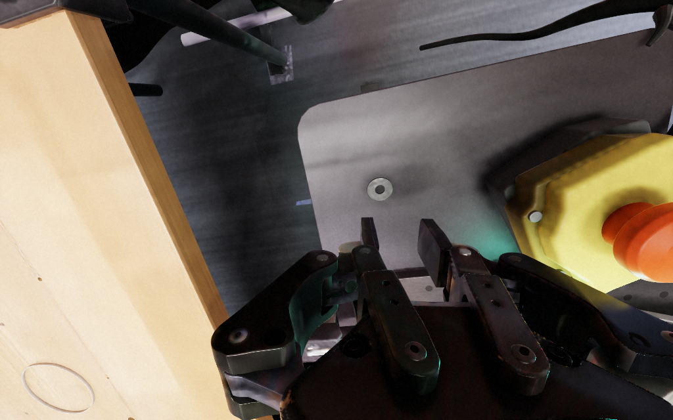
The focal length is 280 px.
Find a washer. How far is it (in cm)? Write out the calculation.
Location: (379, 181)
Edge pixels: (366, 189), (392, 189)
Size in the image = 392 - 366 = 26 px
Actual size ~ 2.0 cm
Distance from the camera = focal length * actual size / size in the image = 280 * 2.0 / 26 = 21.5 cm
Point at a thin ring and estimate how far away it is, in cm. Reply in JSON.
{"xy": [91, 392], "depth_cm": 31.2}
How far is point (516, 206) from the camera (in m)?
0.180
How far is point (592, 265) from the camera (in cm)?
16.5
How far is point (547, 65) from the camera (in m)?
0.182
